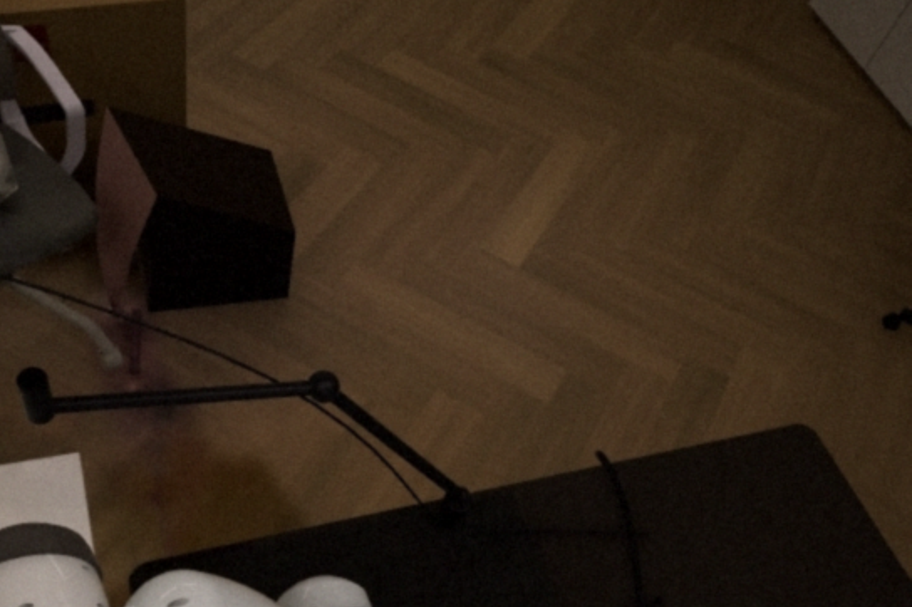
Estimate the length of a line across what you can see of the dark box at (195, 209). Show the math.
Real span ≈ 46.8 cm
Edges: (195, 131), (195, 306)
Span in the image = 306 − 131 = 175 px
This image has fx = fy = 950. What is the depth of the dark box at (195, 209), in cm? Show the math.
Depth = focal length × real span / span in the image = 950 × 46.8 / 175 = 254.1 cm
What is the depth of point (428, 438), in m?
2.514
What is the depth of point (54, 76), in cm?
215.2
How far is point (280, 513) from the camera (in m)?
2.320
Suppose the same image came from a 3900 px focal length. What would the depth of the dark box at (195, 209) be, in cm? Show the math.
Depth = focal length × real span / span in the image = 3900 × 46.8 / 175 = 1043.0 cm
